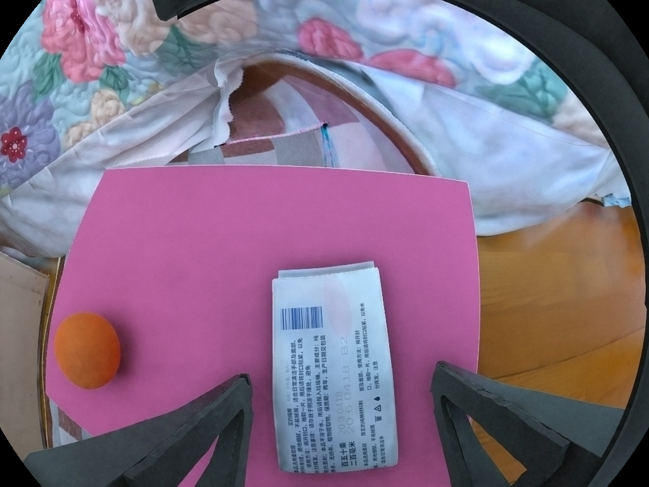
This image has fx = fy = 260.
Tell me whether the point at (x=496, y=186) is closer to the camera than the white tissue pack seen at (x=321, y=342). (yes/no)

No.

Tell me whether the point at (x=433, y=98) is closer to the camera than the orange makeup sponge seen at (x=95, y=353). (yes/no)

No.

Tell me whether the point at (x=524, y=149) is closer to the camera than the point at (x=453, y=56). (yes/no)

No.

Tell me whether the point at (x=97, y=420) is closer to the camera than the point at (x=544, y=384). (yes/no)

Yes.

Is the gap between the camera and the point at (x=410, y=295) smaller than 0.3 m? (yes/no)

Yes.

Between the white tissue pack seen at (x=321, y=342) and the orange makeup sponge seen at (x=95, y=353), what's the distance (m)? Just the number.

0.110

